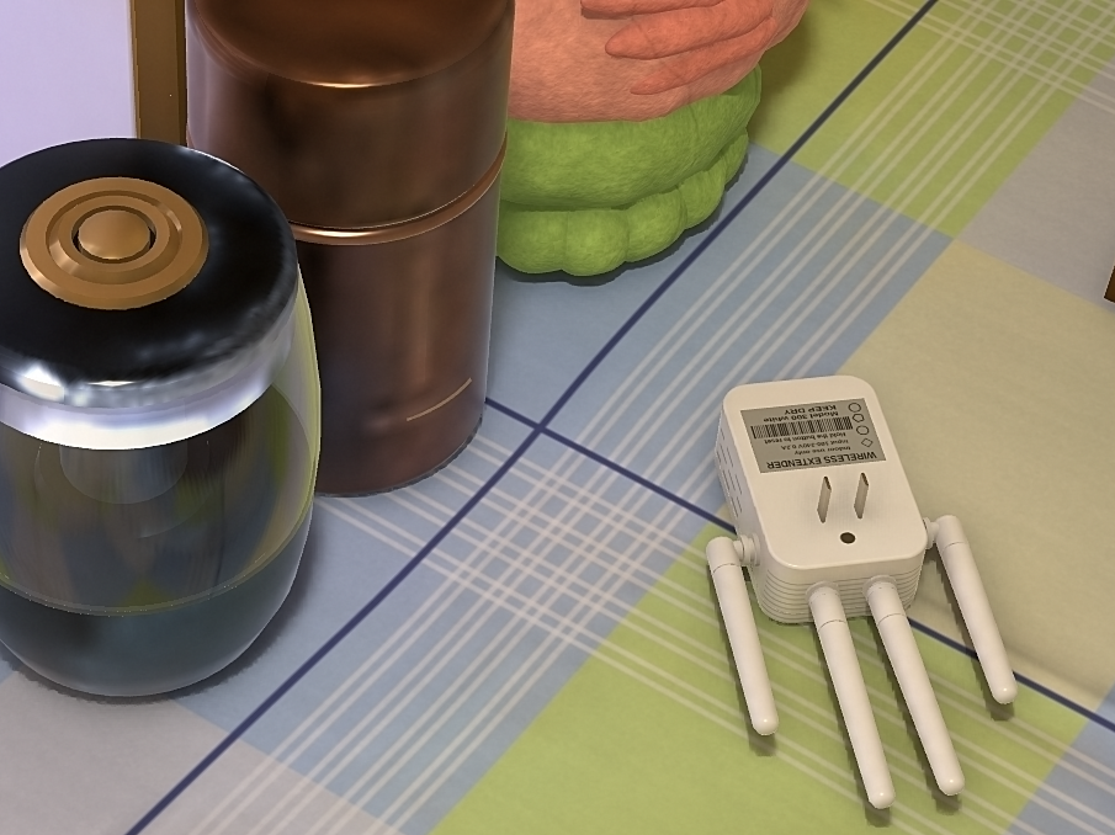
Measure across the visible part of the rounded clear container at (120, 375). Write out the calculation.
Real size ≈ 18.2 cm
Endpoints: (120, 138), (120, 695)
Size in the image = 695 − 138 = 557 px
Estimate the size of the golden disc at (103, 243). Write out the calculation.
Real size ≈ 5.8 cm
Endpoints: (19, 243), (209, 243)
Size in the image = 209 − 19 = 190 px
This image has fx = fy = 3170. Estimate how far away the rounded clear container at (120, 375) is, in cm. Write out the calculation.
Depth = focal length × real size / size in the image = 3170 × 18.2 / 557 = 103.6 cm
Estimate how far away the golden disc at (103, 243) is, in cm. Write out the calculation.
Depth = focal length × real size / size in the image = 3170 × 5.8 / 190 = 96.8 cm
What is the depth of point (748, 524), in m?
1.098
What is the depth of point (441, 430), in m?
1.118
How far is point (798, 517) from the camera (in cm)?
108.4
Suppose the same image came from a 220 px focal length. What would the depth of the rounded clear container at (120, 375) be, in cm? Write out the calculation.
Depth = focal length × real size / size in the image = 220 × 18.2 / 557 = 7.2 cm
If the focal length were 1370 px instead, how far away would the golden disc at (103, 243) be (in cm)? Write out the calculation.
Depth = focal length × real size / size in the image = 1370 × 5.8 / 190 = 41.8 cm
